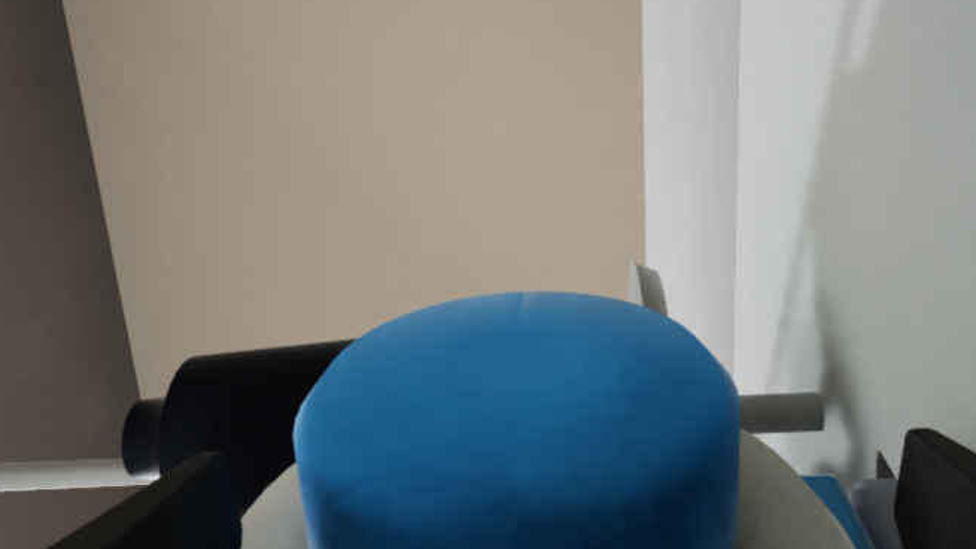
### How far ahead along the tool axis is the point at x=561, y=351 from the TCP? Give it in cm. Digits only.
2

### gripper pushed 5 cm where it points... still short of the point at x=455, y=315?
No.

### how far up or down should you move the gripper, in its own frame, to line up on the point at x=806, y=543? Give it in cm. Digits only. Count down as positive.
+2

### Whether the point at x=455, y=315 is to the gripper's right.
No.

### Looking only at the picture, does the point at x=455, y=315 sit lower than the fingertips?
No.

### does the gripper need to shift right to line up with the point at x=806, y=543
Yes.

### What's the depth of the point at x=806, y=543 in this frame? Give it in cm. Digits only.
13

